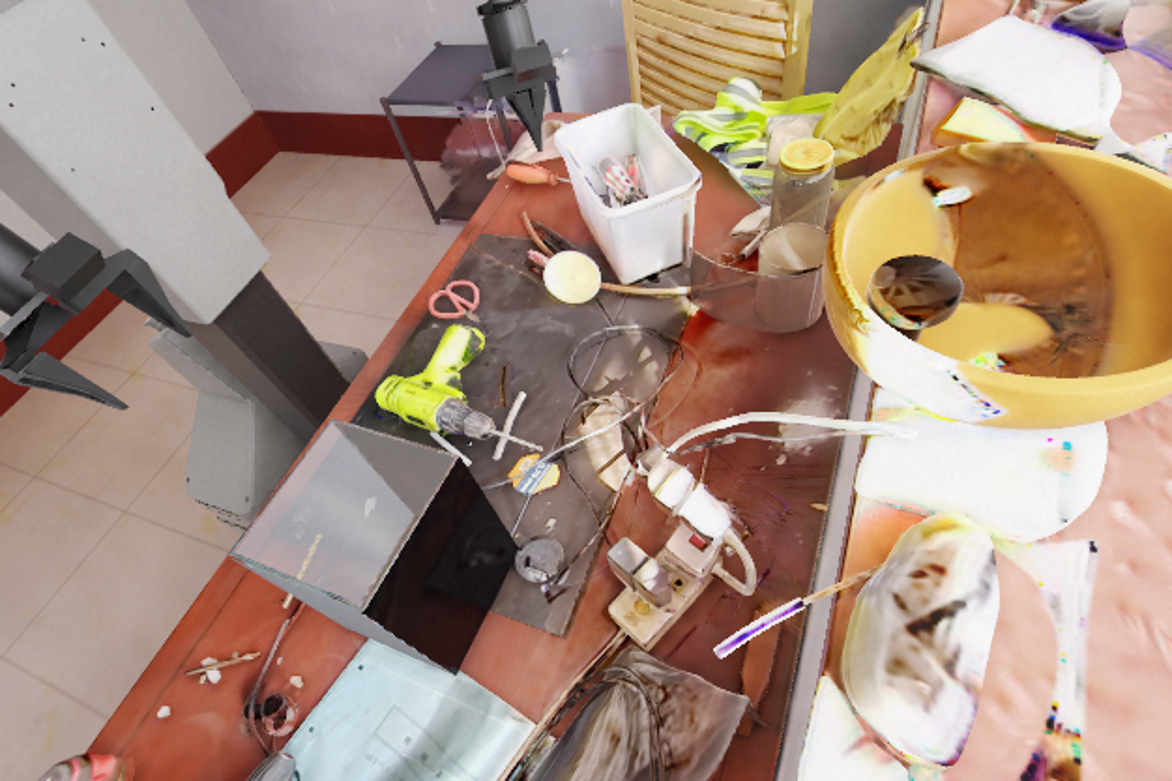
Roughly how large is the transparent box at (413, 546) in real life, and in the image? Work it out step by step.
Real size: about 24.1 cm
Edge pixels: (282, 481), (498, 589)
Size in the image = sqrt((498 - 282)^2 + (589 - 481)^2) = 241 px
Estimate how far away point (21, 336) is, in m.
0.500
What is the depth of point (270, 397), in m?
1.131
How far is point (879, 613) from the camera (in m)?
0.355
